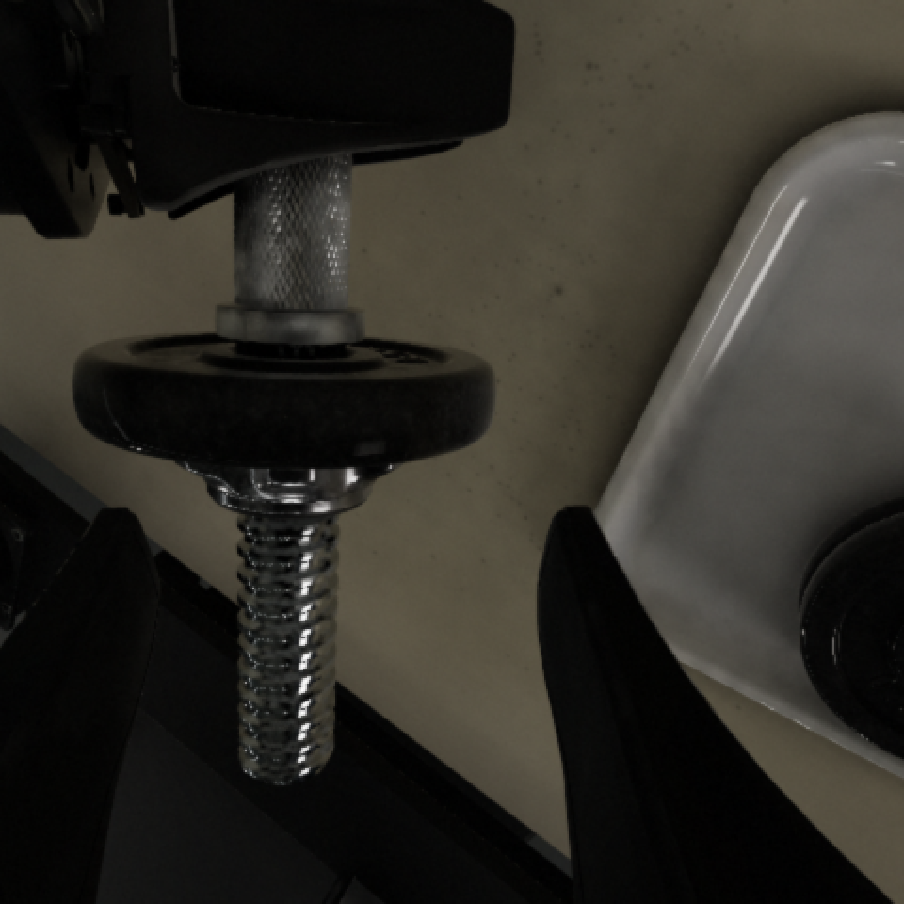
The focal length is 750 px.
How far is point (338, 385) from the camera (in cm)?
13.1
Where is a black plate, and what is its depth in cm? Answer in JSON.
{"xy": [330, 411], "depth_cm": 13.0}
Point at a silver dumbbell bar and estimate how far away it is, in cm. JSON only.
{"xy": [283, 750], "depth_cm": 18.3}
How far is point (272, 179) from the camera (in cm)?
15.0
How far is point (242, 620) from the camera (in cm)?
18.1
